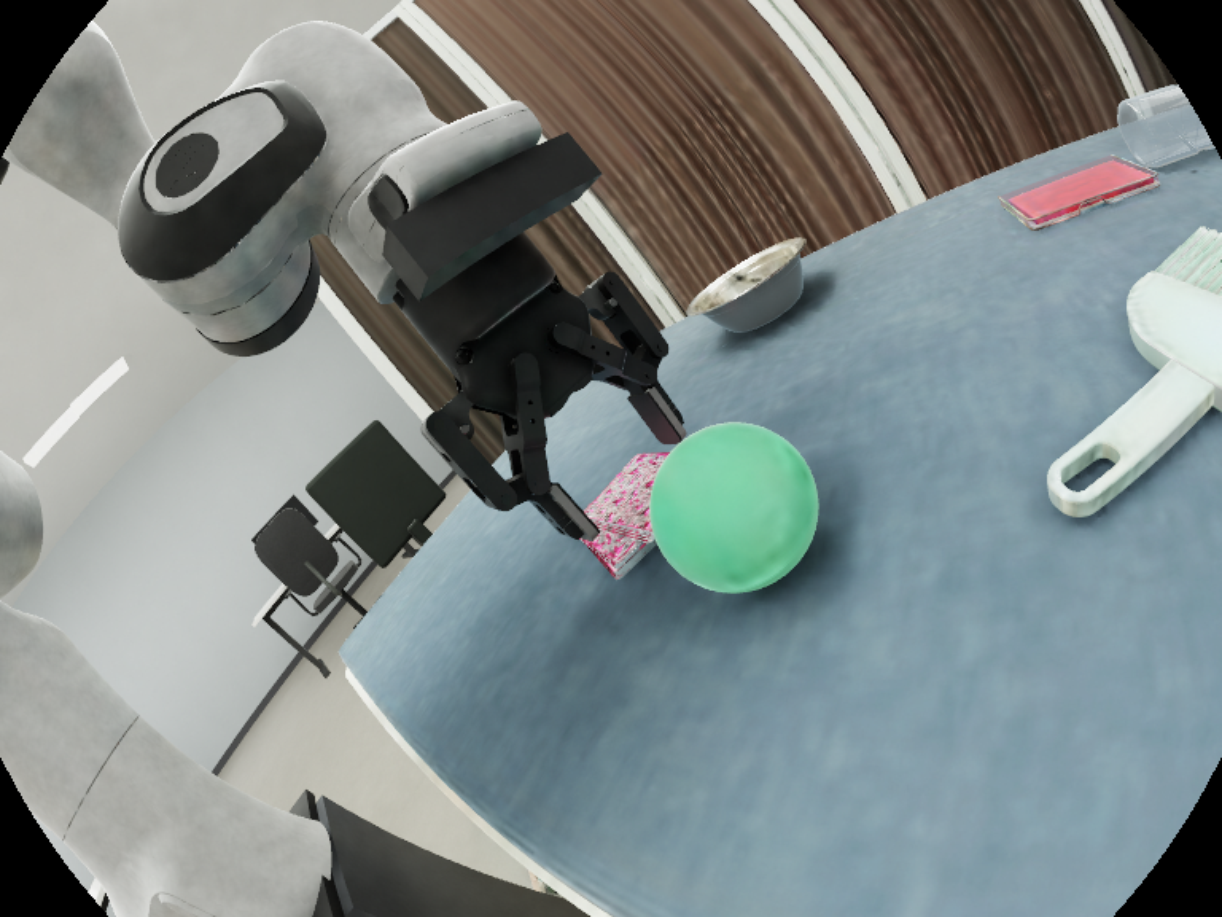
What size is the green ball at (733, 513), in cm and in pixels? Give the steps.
True span: about 5.9 cm
Endpoints: (733, 422), (733, 593)
Span in pixels = 593 - 422 = 171 px
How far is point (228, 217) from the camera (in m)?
0.127
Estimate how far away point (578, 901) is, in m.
0.110
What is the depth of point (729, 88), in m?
0.613
